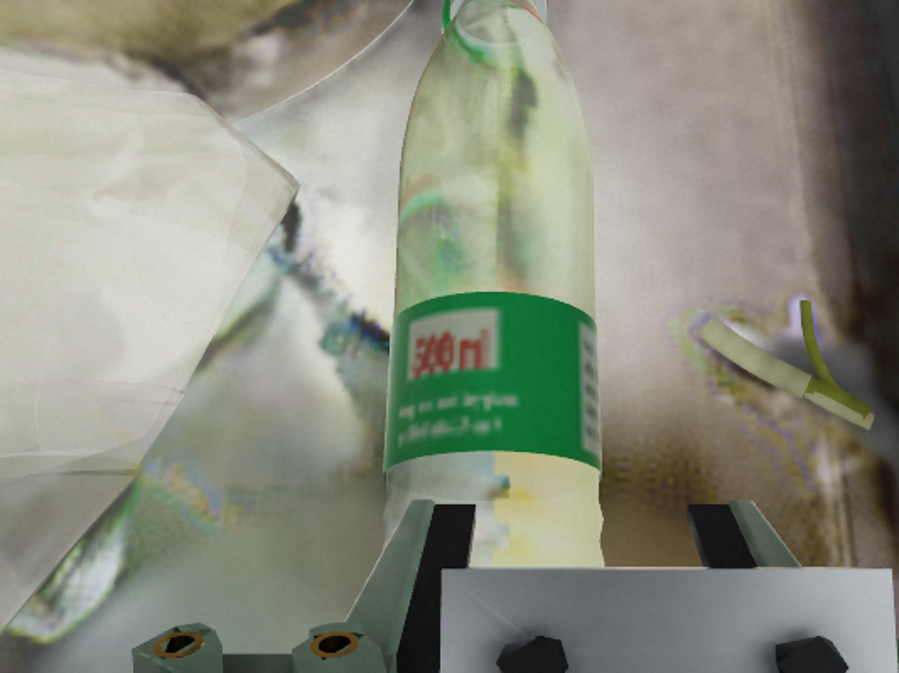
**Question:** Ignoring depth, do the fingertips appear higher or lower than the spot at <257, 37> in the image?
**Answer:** lower

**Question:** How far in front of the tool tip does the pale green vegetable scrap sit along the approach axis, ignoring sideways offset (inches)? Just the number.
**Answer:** 5.6

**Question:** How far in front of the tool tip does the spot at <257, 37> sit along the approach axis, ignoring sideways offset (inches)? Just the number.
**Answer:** 7.0

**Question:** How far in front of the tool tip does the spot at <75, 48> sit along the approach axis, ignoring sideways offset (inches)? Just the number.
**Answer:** 5.9

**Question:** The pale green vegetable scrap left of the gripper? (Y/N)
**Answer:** N

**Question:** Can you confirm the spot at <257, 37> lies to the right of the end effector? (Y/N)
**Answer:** N

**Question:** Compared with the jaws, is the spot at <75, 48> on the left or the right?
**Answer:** left

